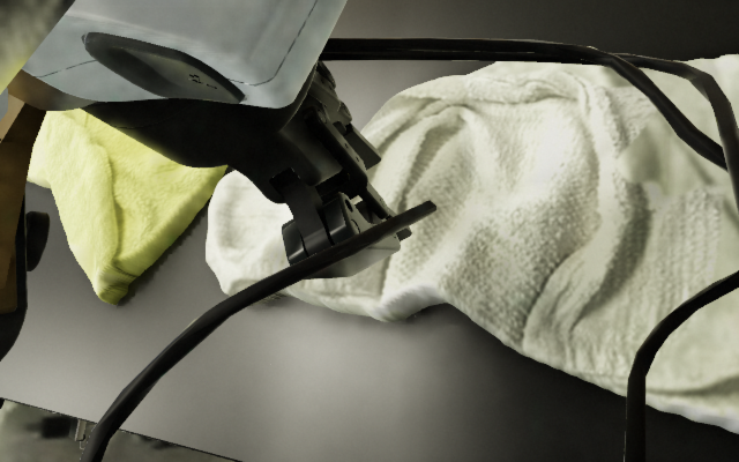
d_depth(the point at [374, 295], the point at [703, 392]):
8.3 cm.
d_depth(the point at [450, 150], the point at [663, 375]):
8.5 cm.
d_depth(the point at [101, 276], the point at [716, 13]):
11.1 cm.
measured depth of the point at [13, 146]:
16.7 cm.
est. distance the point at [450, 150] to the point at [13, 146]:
23.7 cm.
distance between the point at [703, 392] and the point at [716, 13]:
21.2 cm.
